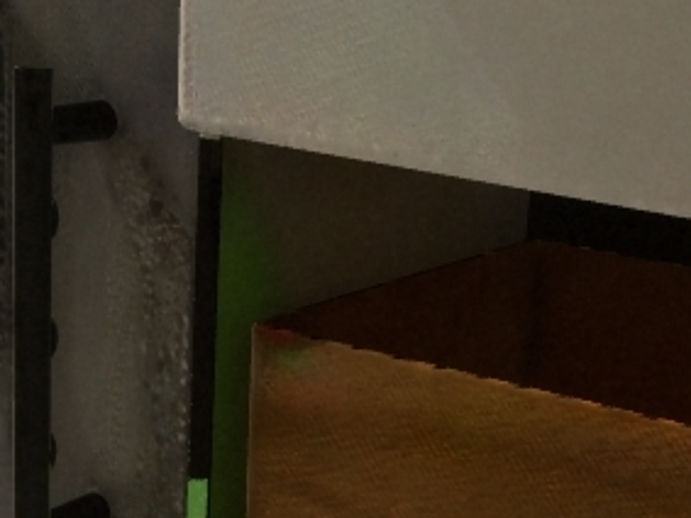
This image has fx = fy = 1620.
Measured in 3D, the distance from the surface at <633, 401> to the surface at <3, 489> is 29.6 cm.
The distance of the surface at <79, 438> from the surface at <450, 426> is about 18.3 cm.
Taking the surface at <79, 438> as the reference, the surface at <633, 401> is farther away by 10.2 cm.
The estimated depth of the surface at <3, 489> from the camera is 69.9 cm.
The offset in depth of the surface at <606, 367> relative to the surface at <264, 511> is 16.5 cm.
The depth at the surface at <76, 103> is 62.2 cm.
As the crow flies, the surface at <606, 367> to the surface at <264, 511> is 23.2 cm.
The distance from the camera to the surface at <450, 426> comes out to 56.1 cm.
